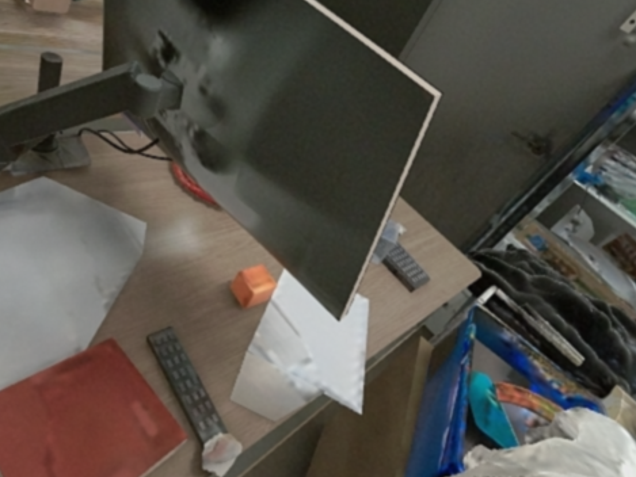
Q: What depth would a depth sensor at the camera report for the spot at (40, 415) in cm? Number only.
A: 48.2
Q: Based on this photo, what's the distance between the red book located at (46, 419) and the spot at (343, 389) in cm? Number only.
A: 46.6
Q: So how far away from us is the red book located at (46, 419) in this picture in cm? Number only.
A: 48.3
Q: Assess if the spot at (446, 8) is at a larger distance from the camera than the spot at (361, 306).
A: Yes
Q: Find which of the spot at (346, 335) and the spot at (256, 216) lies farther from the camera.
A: spot at (346, 335)
